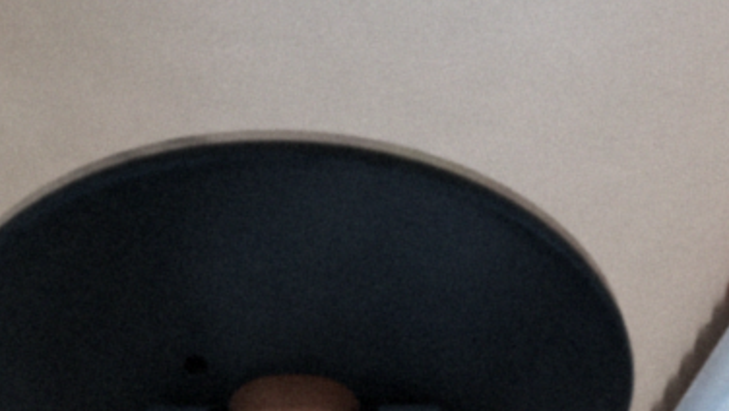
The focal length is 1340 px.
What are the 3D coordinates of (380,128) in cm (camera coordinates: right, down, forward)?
(0.3, -1.4, 24.7)

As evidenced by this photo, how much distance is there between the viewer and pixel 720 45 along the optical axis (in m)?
0.235

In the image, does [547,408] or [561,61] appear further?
[561,61]

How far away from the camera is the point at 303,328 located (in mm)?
106

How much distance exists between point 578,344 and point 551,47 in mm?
132

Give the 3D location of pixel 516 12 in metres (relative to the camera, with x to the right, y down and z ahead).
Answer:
(0.026, -0.033, 0.230)

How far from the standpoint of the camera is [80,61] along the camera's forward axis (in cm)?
23.7

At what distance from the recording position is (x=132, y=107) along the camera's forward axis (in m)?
0.244

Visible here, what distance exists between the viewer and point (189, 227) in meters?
0.099

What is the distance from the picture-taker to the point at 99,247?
101 mm

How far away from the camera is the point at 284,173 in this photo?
9.7 centimetres

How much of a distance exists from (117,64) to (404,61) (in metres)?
0.051

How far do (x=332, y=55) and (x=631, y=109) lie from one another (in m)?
0.055

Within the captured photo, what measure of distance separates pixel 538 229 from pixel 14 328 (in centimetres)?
4.2

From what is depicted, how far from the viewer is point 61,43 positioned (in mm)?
234

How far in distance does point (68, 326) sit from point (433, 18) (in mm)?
136

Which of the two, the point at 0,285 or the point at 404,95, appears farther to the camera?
the point at 404,95

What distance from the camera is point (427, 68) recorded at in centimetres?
23.8

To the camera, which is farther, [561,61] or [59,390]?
[561,61]

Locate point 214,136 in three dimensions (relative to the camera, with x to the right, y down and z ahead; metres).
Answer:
(-0.011, -0.005, 0.098)

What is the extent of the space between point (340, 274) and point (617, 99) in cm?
15.1
